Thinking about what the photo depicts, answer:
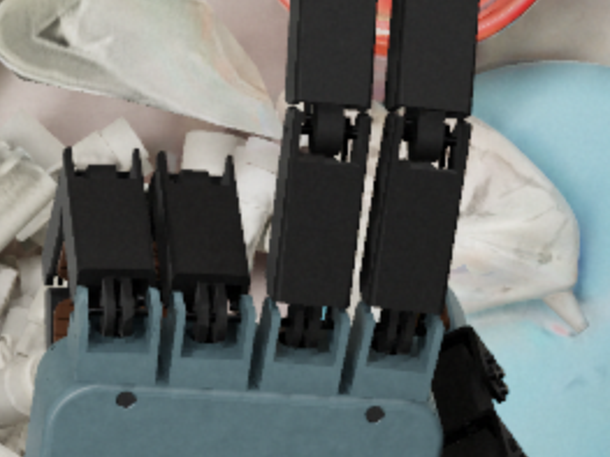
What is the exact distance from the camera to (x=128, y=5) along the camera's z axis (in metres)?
1.784

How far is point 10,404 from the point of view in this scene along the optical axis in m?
1.792

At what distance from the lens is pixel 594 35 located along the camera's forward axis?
1.862 m

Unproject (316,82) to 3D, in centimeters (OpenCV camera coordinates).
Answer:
(0.3, -3.8, 137.1)

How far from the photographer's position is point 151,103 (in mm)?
1781

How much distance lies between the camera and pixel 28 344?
5.889 feet

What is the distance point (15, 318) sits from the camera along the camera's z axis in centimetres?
182.0

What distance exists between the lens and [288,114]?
1376mm

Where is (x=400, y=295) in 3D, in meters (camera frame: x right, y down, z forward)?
(0.025, 0.018, 1.382)

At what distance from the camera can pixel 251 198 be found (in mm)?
1818

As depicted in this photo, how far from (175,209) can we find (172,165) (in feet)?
1.499

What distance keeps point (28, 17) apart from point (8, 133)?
0.055 m

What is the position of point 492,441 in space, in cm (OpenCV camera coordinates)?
(5.3, 6.0, 146.8)

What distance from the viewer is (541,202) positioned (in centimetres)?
180.7
